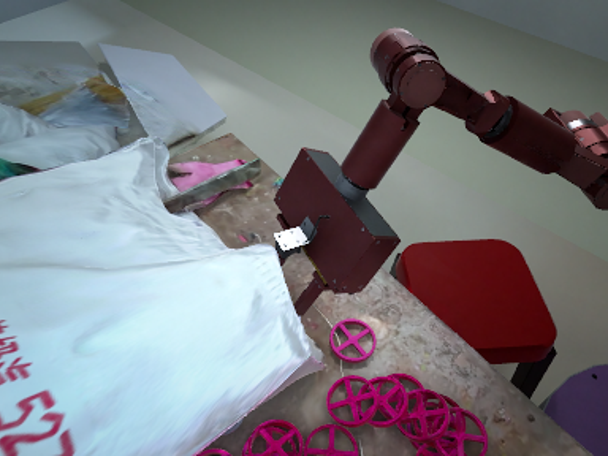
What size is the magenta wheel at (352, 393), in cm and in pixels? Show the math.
True span ≈ 6.5 cm
Edge pixels: (352, 375), (352, 427)
Span in pixels = 427 - 375 = 52 px
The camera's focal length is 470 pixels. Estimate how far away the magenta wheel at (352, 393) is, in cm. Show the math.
Distance from the camera = focal length * true span / span in pixels = 470 * 6.5 / 52 = 58.8 cm
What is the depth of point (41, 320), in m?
0.477
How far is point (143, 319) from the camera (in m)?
0.486
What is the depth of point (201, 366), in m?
0.484
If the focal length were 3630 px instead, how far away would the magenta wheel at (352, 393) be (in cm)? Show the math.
Distance from the camera = focal length * true span / span in pixels = 3630 * 6.5 / 52 = 453.8 cm
